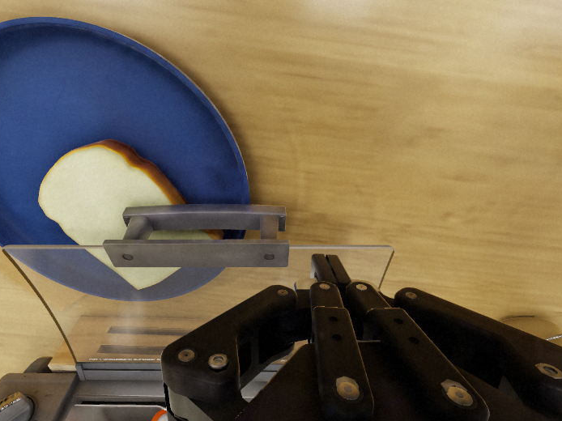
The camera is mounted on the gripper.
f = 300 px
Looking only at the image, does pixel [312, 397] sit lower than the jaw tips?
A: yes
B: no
A
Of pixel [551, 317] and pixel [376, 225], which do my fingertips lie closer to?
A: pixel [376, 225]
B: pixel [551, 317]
A
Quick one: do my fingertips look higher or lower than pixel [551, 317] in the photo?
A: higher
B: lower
A
